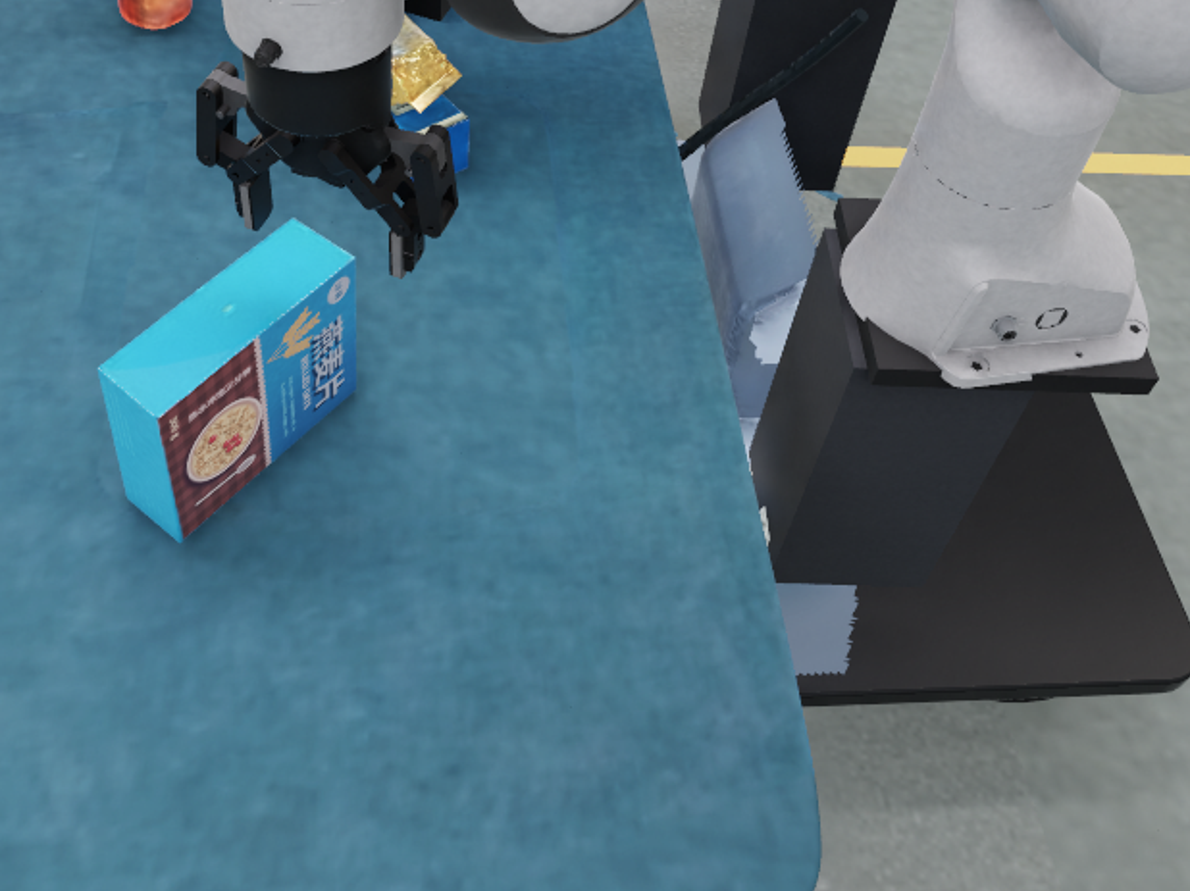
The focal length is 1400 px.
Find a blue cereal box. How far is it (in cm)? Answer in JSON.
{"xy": [272, 314], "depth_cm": 84.0}
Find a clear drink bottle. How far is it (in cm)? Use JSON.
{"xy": [149, 0], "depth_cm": 119.6}
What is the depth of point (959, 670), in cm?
146.3
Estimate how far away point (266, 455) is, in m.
0.920
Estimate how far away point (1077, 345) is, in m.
1.012
